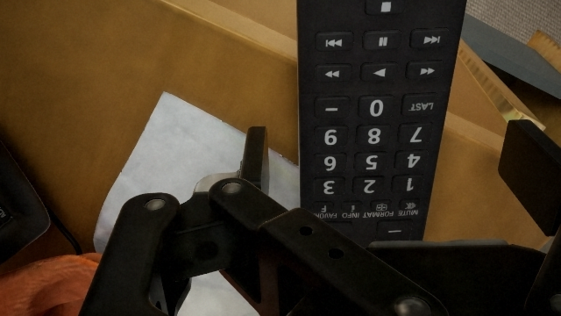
1. Tell me: the black power cord near (51, 212) or the surface at (496, 281), which is nearer the camera?
Looks like the surface at (496, 281).
2. The surface at (438, 143): how much farther than the surface at (470, 274)?
I'd say 6.7 centimeters.
3. what's the real distance the surface at (536, 314) to the black power cord near (51, 212)
It's about 18.8 centimeters.
4. From the camera, how far is the surface at (375, 126)?
Estimated at 15.4 centimeters.
5. Which has more distance from the camera: the surface at (304, 190) or the surface at (452, 244)?
My answer is the surface at (304, 190).
6. What's the z-distance of the surface at (536, 314) from the camera?
7.7 centimeters.
